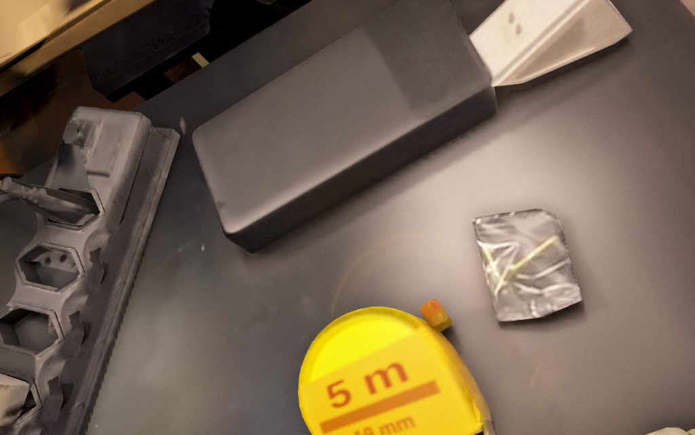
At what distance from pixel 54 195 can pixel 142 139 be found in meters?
0.055

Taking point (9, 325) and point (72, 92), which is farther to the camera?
point (72, 92)

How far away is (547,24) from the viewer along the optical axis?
0.884 ft

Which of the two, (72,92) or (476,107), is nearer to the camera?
(476,107)

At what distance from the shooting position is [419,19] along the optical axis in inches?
11.81

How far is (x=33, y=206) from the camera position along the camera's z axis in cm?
30.4

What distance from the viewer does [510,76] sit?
10.89 inches

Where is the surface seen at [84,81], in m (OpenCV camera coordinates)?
(-0.408, -0.210, 0.946)

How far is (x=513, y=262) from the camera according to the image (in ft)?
0.897

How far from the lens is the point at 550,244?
0.271 metres

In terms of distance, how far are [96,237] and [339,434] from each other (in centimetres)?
16.8

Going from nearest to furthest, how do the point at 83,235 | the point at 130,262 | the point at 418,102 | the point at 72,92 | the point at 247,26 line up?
the point at 418,102, the point at 83,235, the point at 130,262, the point at 247,26, the point at 72,92

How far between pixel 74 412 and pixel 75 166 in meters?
0.132

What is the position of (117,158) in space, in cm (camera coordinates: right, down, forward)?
(-12.4, -3.2, 32.9)

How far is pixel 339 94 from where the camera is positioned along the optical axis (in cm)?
30.2

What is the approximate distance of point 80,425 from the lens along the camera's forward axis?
0.321 metres

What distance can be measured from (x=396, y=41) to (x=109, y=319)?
0.213 metres
